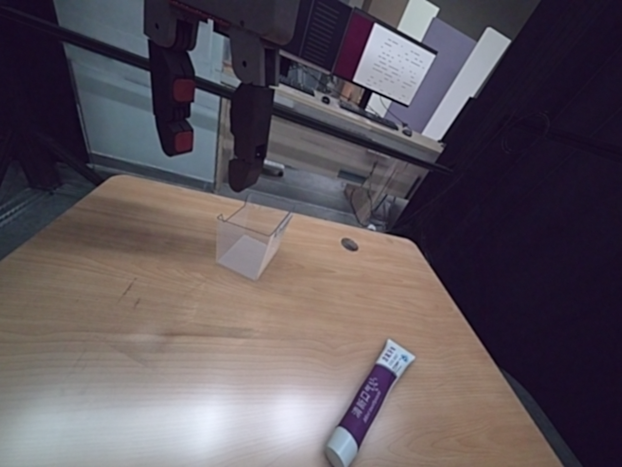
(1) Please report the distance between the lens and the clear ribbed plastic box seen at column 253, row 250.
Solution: 33.6 cm
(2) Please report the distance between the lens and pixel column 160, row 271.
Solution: 34.0 cm
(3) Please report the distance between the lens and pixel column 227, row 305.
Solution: 33.5 cm
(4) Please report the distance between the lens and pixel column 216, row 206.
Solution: 50.3 cm
